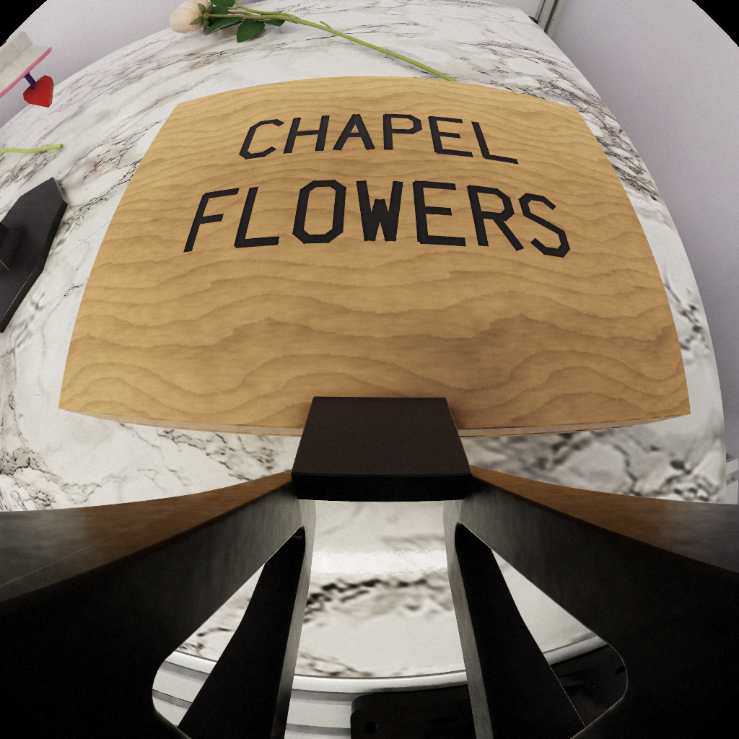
Q1. How long would a straight line from the point at [361, 731] to the point at [310, 360] be? (Unit: cm) Number only.
A1. 17.9

Q2. Give the 3D distance separating the point at [298, 197] and the wooden box @ [497, 219]. (Unit: cm) Number only.
A2. 5.9

Q3. Quick one: depth of the pale roses @ [247, 29]? (Unit: cm) Number only.
A3. 21.3

